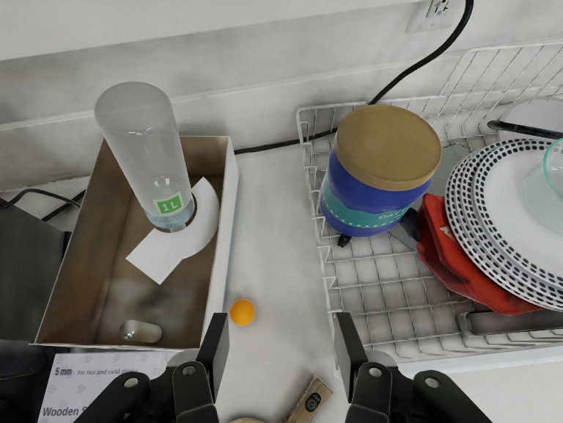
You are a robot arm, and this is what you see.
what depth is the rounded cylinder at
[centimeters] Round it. 41 cm
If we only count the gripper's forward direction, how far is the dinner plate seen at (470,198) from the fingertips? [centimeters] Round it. 33 cm
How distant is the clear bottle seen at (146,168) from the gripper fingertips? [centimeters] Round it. 23 cm
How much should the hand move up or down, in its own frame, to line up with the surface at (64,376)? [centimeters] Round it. down: 22 cm
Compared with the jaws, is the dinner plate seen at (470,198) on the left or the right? right
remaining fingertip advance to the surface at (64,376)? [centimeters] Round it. 20 cm
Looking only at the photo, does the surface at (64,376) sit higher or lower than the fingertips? lower
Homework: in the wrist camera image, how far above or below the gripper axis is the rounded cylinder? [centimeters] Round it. down: 15 cm
